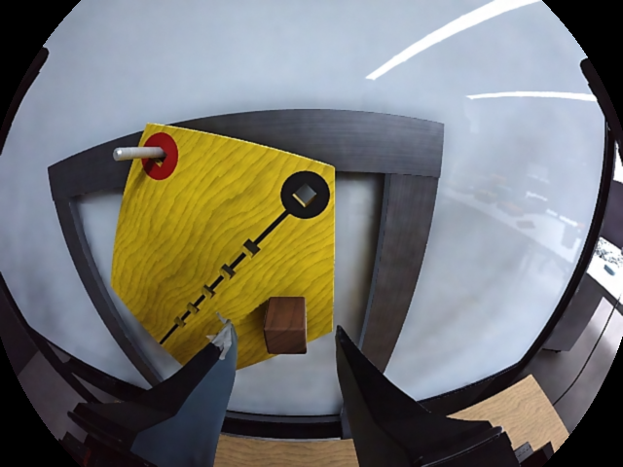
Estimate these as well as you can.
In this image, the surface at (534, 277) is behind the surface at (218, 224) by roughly six centimetres.
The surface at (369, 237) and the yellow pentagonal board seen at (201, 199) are ten centimetres apart.
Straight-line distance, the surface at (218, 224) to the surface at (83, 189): twelve centimetres.
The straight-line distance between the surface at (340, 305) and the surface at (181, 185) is thirteen centimetres.
